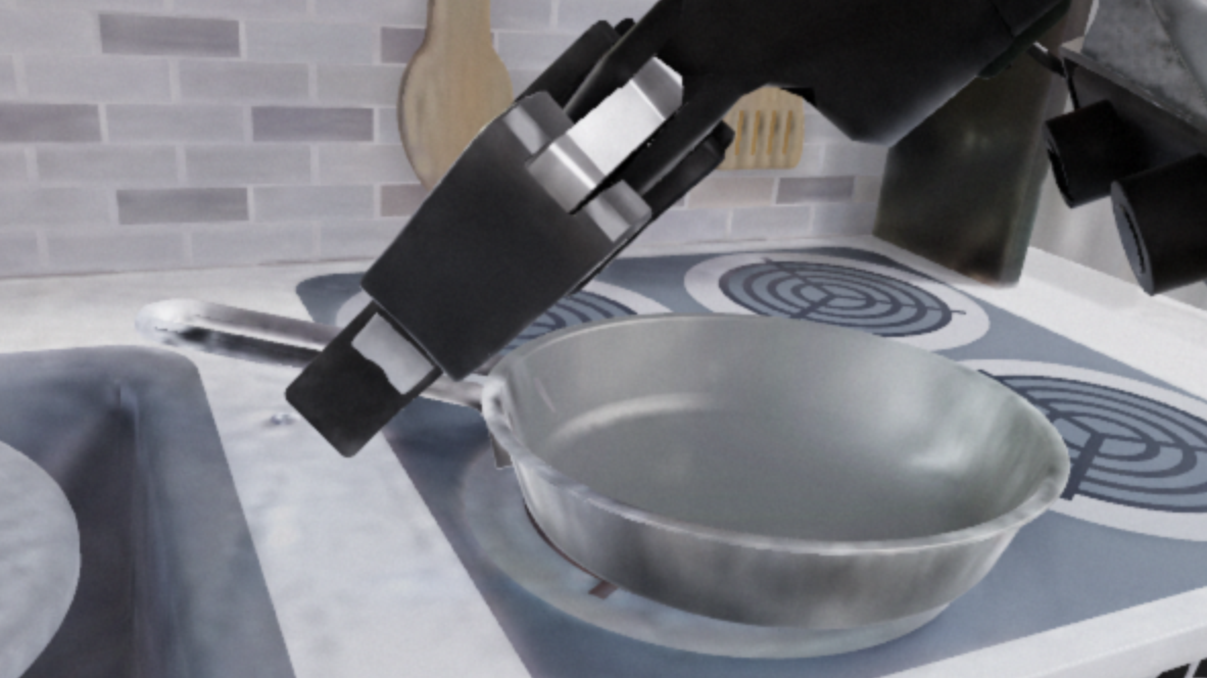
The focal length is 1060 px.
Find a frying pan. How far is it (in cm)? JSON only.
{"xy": [709, 411], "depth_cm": 28.6}
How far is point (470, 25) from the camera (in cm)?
37.8
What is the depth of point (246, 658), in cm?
18.2
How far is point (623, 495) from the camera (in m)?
0.240
